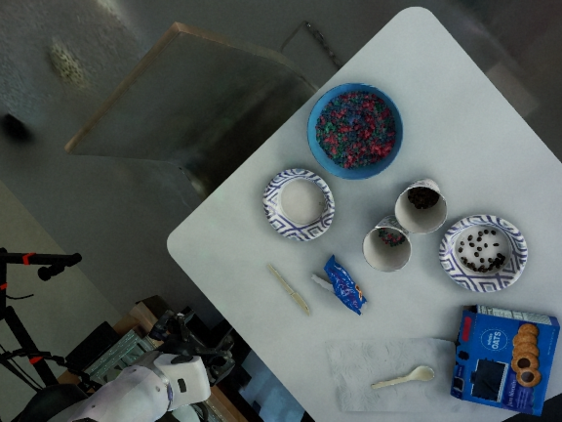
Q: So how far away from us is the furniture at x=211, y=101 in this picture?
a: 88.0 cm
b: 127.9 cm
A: b: 127.9 cm
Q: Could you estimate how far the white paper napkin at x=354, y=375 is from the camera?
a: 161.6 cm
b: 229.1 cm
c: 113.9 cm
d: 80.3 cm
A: c: 113.9 cm
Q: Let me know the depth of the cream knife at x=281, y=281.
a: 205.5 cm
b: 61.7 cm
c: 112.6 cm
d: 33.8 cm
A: c: 112.6 cm
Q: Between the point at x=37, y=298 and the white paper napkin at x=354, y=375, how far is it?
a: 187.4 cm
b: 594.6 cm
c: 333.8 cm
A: a: 187.4 cm
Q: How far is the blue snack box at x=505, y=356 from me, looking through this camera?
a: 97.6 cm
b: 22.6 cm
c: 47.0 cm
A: a: 97.6 cm
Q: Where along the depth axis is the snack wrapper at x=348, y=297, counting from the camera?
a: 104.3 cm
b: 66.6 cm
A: a: 104.3 cm
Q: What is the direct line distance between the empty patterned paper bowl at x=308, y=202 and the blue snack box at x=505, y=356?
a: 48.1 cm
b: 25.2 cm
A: a: 48.1 cm
